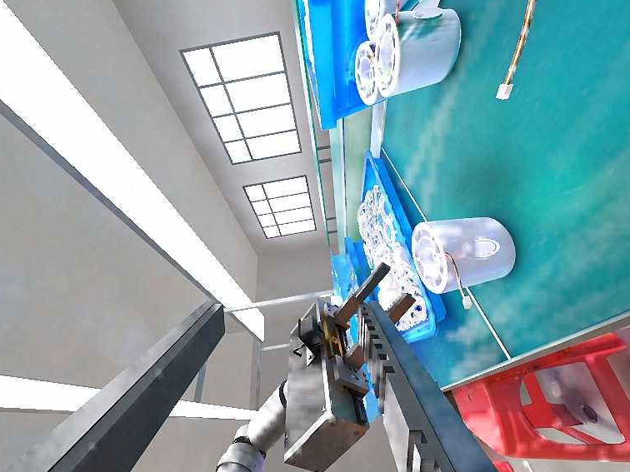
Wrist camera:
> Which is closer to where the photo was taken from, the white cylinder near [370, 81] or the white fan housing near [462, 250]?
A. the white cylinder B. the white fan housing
B. the white fan housing
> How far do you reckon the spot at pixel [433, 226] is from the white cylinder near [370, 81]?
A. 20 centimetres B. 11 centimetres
A. 20 centimetres
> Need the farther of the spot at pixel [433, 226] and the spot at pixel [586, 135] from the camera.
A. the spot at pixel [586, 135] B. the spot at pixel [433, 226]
B. the spot at pixel [433, 226]
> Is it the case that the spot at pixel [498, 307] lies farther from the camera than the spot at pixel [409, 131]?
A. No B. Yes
A. No
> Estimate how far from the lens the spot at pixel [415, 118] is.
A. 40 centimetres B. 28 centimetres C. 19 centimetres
B. 28 centimetres
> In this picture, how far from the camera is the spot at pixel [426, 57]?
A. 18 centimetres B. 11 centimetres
A. 18 centimetres
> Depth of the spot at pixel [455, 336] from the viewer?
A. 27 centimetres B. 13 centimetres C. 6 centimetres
A. 27 centimetres
